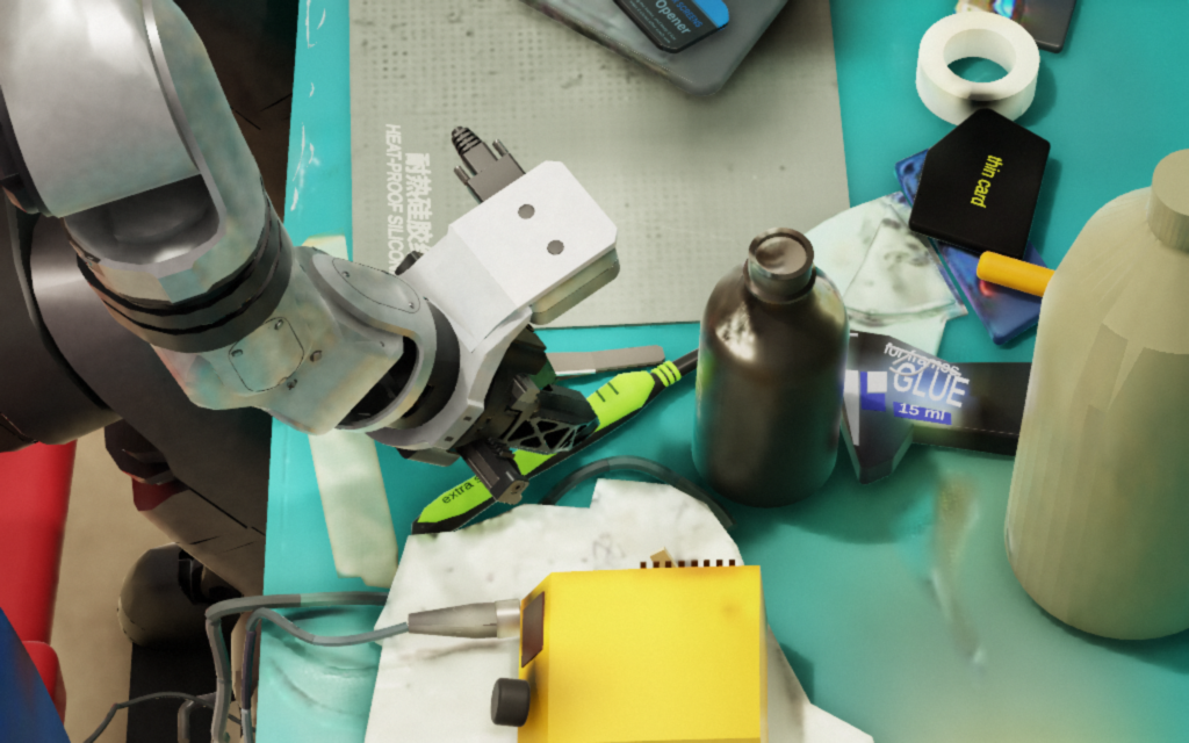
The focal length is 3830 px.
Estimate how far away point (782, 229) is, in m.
1.447
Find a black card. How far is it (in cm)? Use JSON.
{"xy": [1003, 161], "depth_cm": 162.1}
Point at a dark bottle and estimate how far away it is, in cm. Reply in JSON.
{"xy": [785, 420], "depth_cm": 148.2}
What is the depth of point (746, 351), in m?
1.456
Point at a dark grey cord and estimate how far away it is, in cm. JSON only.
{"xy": [699, 492], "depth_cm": 153.3}
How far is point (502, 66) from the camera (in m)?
1.665
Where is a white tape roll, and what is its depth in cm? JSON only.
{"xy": [936, 57], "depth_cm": 164.8}
